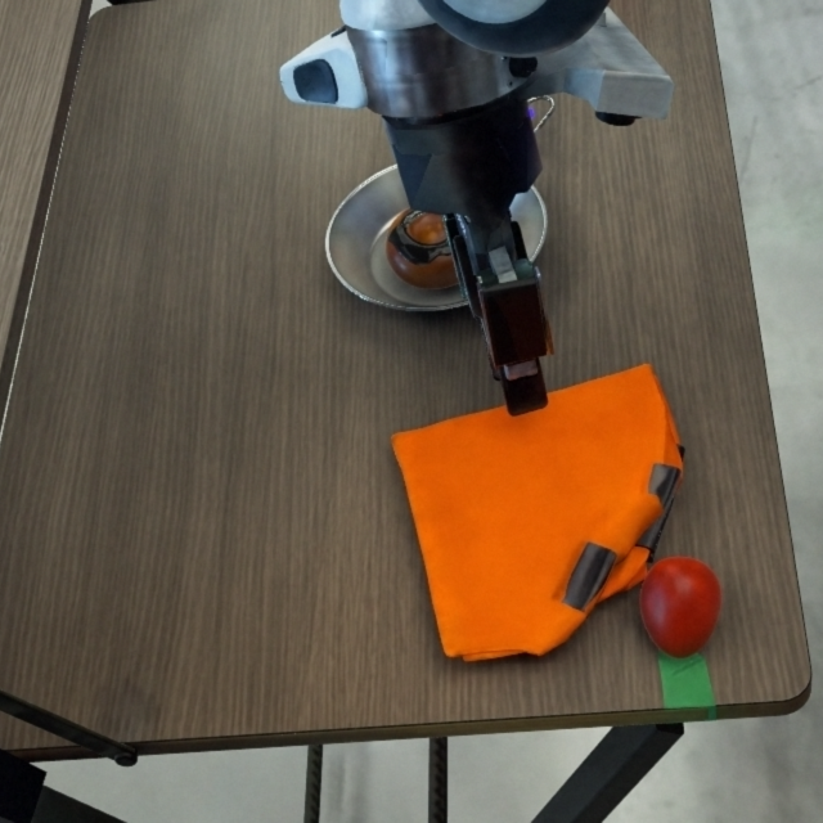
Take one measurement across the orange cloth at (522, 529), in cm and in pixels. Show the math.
Actual size ≈ 14.0 cm
Opposite edges: (423, 557), (680, 485)
Apparent size = √((680 − 423)² + (557 − 485)²) = 267 px
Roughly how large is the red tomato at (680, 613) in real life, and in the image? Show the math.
Actual size ≈ 5.0 cm
Opposite edges: (680, 557), (680, 658)
Apparent size = 658 − 557 = 101 px
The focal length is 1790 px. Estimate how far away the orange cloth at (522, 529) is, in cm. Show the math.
Depth = focal length × actual size ÷ apparent size = 1790 × 14.0 ÷ 267 = 93.9 cm
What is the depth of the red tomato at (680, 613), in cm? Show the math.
Depth = focal length × actual size ÷ apparent size = 1790 × 5.0 ÷ 101 = 88.6 cm
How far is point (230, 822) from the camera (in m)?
1.67
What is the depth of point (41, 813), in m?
0.94
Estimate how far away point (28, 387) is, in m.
1.09
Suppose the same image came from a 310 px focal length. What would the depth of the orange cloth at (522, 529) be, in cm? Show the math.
Depth = focal length × actual size ÷ apparent size = 310 × 14.0 ÷ 267 = 16.3 cm
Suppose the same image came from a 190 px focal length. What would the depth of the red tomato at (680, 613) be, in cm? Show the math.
Depth = focal length × actual size ÷ apparent size = 190 × 5.0 ÷ 101 = 9.4 cm
